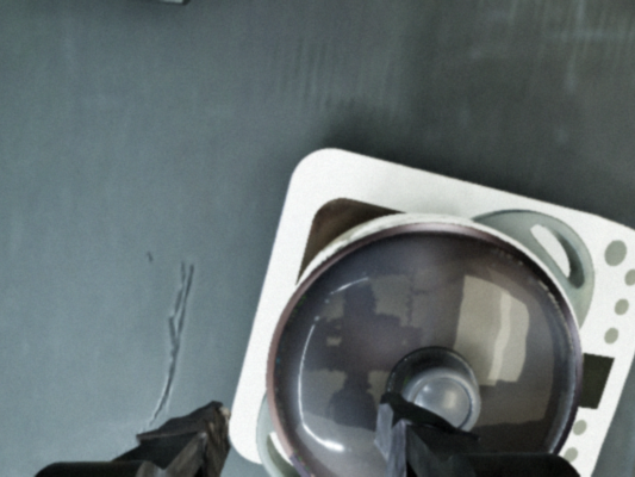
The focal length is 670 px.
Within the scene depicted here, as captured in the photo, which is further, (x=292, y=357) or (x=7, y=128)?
(x=7, y=128)

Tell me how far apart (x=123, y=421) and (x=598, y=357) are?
241 millimetres

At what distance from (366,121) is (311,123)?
0.027 meters

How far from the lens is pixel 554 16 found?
0.325m

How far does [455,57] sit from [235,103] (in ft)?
0.360

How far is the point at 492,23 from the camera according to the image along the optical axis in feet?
1.066

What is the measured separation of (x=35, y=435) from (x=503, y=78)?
30.3cm

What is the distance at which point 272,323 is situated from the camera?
30.9 centimetres

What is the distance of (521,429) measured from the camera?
0.242 m

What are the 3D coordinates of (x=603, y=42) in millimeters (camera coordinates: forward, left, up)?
(328, -139, 95)

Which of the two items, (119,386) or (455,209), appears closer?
(455,209)

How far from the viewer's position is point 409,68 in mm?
327

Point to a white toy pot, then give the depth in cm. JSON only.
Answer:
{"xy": [574, 247], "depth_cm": 25.6}

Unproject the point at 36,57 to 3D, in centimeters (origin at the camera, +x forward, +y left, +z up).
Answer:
(32.2, 13.7, 8.8)

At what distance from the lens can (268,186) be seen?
1.096ft

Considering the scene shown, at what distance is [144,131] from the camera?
0.328 m

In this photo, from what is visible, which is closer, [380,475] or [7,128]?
[380,475]

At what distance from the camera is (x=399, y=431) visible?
0.530 feet
